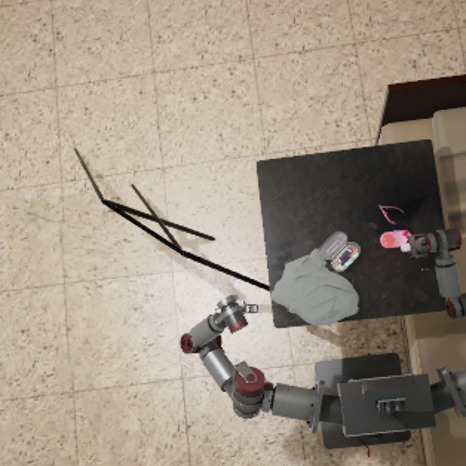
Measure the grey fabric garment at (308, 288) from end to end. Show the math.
Physical size ~ 30.3 cm
Edge pixels: (285, 264), (338, 320)
Size in pixels = sqrt((338 - 285)**2 + (320 - 264)**2) = 77 px
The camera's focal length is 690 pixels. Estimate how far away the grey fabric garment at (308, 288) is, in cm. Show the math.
Distance from the camera = focal length * physical size / size in pixels = 690 * 30.3 / 77 = 271.5 cm
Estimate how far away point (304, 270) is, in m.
2.729
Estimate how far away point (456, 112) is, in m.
2.980
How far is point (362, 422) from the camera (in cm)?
209.1
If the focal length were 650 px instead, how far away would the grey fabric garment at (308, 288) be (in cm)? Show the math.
Distance from the camera = focal length * physical size / size in pixels = 650 * 30.3 / 77 = 255.8 cm
